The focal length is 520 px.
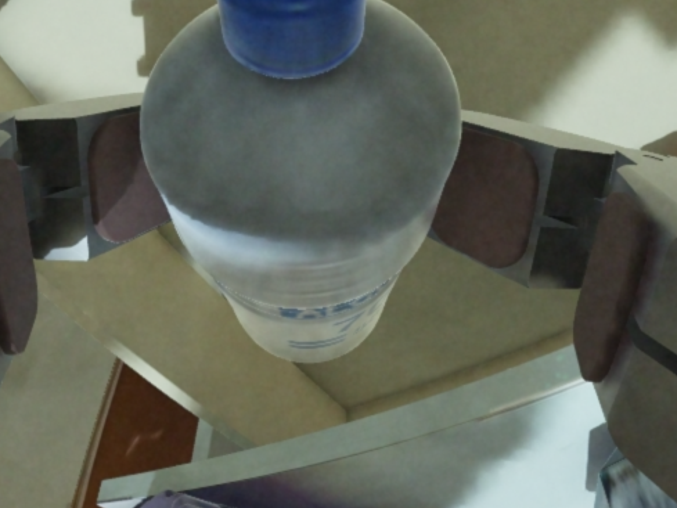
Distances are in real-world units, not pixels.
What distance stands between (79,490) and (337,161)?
0.483 meters

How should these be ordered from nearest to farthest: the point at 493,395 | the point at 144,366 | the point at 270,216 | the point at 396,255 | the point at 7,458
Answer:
1. the point at 270,216
2. the point at 396,255
3. the point at 493,395
4. the point at 144,366
5. the point at 7,458

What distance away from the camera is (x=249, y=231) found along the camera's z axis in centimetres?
8.6

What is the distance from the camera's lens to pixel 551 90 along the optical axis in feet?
0.706

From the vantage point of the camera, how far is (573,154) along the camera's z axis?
0.330 ft

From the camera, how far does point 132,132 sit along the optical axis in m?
0.110

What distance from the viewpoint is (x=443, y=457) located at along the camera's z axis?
0.195 meters

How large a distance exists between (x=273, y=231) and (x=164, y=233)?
20.5 centimetres

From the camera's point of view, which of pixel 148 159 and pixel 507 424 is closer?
pixel 148 159

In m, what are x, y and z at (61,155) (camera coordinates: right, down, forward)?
(-0.059, -0.021, 0.099)

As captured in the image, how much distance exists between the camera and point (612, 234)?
0.246 ft

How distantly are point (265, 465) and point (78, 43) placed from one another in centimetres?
20.4

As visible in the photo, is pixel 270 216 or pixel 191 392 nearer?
pixel 270 216

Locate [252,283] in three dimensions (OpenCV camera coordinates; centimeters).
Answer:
(-1.8, 0.6, 10.6)

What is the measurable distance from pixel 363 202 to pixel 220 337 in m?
0.219

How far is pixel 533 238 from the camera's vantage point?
10.9 centimetres

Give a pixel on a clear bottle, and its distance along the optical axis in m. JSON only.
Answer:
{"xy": [287, 259], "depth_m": 0.090}

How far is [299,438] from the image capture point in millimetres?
212
